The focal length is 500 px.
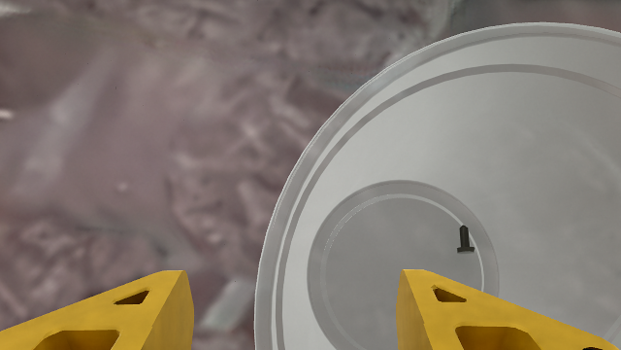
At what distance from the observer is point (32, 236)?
8.39 inches

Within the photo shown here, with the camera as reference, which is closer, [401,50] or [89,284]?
[89,284]

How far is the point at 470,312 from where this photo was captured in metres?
0.078

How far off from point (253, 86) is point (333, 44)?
4.2cm

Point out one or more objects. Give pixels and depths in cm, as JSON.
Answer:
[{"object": "screw", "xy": [465, 230], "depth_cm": 21.6}]

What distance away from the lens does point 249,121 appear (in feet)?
0.739

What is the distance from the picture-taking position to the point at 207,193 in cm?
22.0

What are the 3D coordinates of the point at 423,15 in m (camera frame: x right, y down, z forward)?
(0.053, -0.075, 0.237)

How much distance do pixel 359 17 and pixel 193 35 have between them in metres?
0.077

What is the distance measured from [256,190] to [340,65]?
0.226ft

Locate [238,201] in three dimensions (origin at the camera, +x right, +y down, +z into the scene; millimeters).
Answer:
(-32, 12, 220)

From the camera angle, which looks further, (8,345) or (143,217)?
(143,217)

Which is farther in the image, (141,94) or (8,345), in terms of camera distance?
(141,94)

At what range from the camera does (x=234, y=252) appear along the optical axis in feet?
0.713

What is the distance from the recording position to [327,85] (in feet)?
0.754

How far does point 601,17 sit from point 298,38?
0.482 ft

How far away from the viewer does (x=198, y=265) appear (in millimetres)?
216

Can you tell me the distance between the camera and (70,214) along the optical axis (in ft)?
0.706
